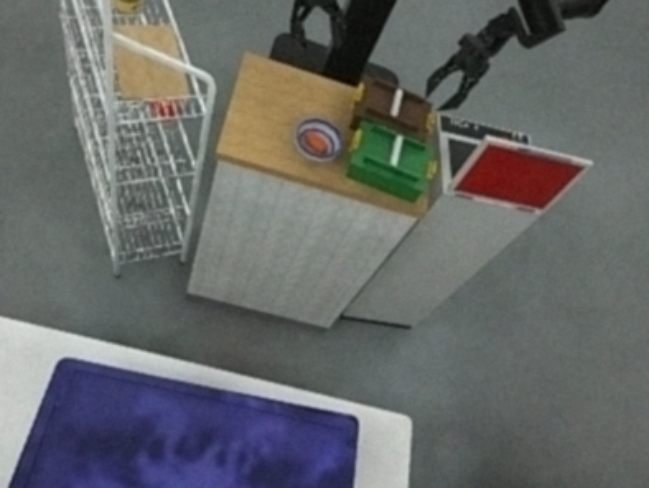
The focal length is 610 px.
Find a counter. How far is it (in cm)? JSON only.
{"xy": [267, 208], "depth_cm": 166.7}
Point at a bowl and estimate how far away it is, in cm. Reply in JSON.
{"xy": [317, 124], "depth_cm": 155.9}
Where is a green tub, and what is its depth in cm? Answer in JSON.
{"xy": [394, 173], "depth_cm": 153.2}
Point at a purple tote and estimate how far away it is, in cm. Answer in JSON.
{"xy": [262, 485], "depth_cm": 99.9}
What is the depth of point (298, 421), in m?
1.069
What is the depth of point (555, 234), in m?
2.975
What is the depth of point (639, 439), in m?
2.571
